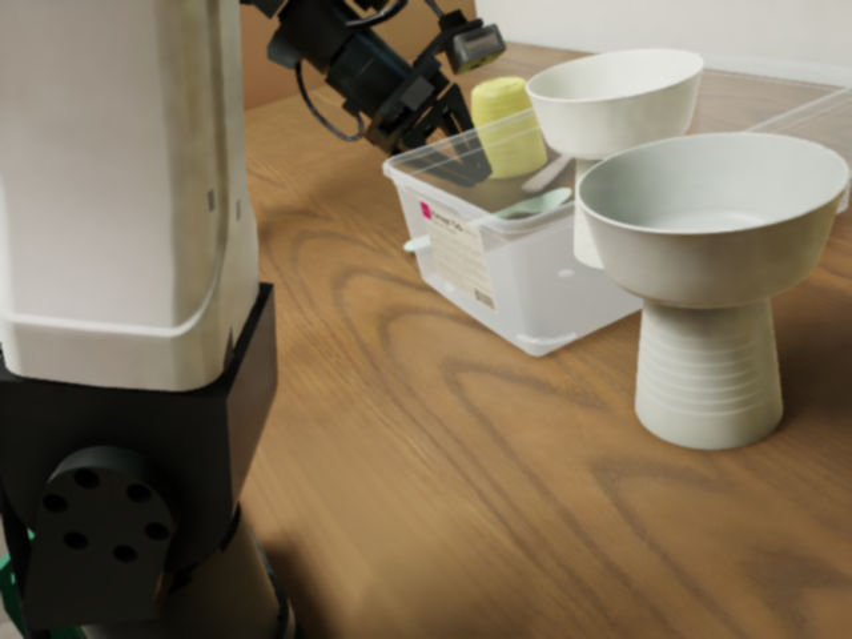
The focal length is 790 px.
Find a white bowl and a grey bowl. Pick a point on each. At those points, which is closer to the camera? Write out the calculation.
White bowl: at (622, 89), depth ≈ 59.3 cm
Grey bowl: at (724, 204), depth ≈ 41.9 cm
Compare the depths: 41.9 < 59.3
Closer to the camera: grey bowl
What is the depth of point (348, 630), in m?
0.348
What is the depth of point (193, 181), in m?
0.179
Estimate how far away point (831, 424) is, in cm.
40.2
